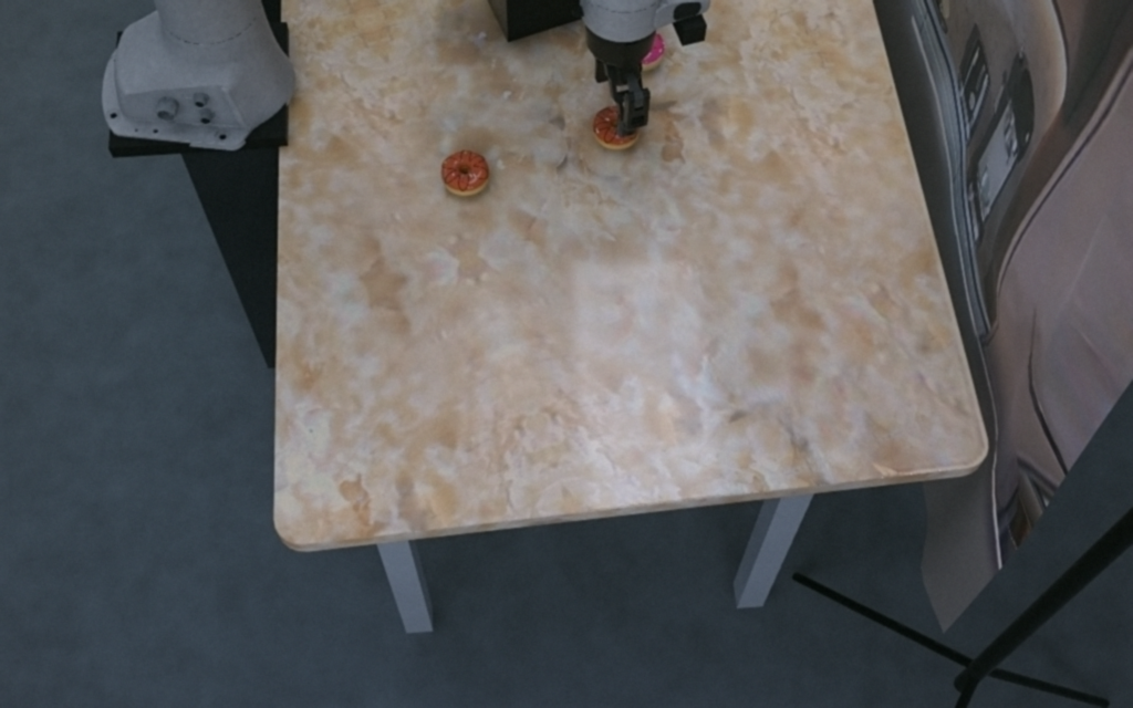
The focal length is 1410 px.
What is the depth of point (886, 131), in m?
1.665
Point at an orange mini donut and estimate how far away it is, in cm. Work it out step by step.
Pixel: (461, 166)
Edges: (441, 173), (488, 173)
Span in pixels = 488 - 441 = 47 px
Actual span ~ 5.3 cm
Distance = focal length * actual span / span in pixels = 1410 * 5.3 / 47 = 159.0 cm
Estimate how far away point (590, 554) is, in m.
2.200
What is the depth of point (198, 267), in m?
2.427
